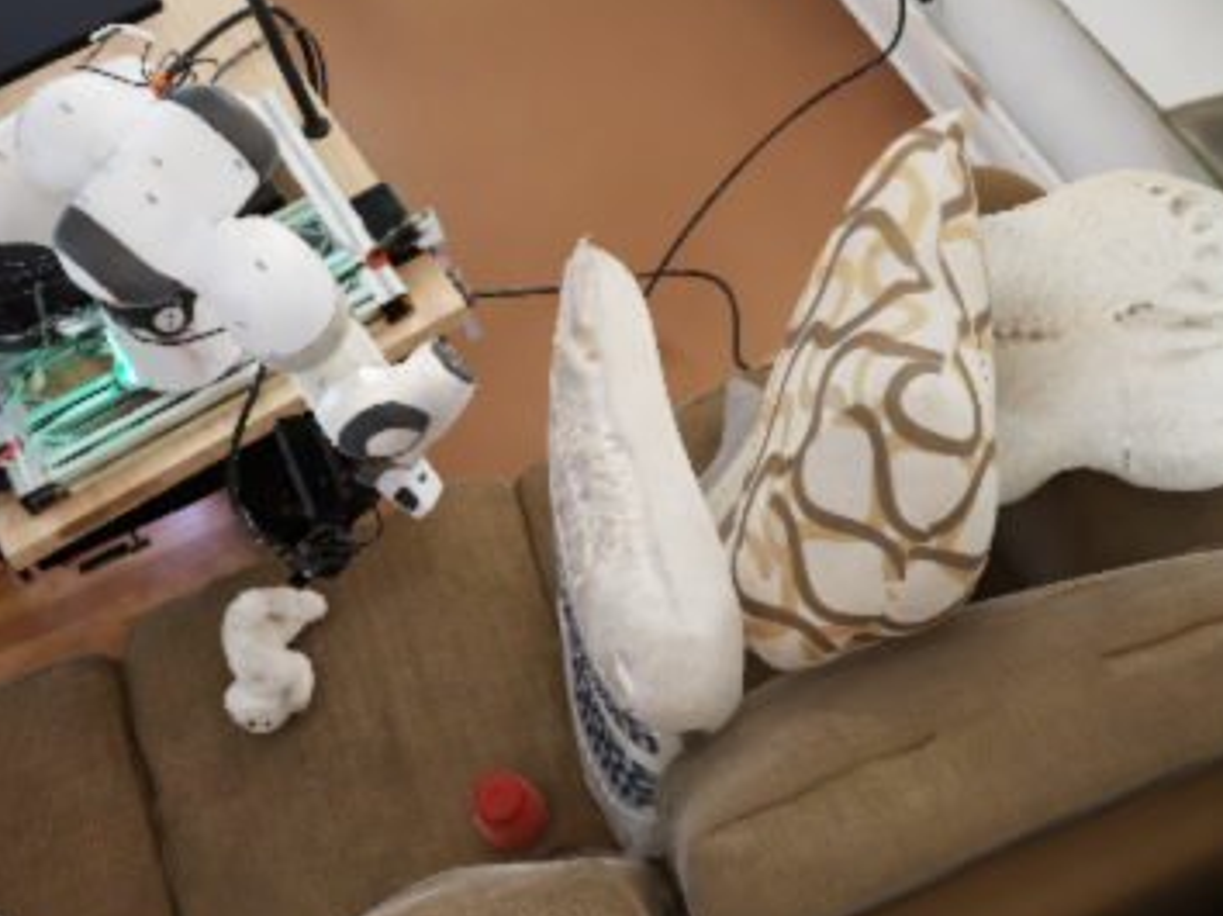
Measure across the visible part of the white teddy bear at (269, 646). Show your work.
Real span ~ 17.8 cm
Edge pixels: (252, 732), (281, 588)
Span in pixels = sqrt((281 - 252)**2 + (732 - 588)**2) = 147 px
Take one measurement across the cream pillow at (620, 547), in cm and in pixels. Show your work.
Real span ~ 17.1 cm
Edge pixels: (553, 554), (718, 538)
Span in pixels = sqrt((718 - 553)**2 + (554 - 538)**2) = 166 px
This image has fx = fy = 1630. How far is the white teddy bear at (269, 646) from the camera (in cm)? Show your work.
Depth = focal length * real span / span in pixels = 1630 * 17.8 / 147 = 197.4 cm
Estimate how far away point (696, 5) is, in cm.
336.3
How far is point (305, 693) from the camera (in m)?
1.962
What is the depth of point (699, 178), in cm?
307.4
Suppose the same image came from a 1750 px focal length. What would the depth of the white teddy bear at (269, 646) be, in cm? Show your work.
Depth = focal length * real span / span in pixels = 1750 * 17.8 / 147 = 211.9 cm
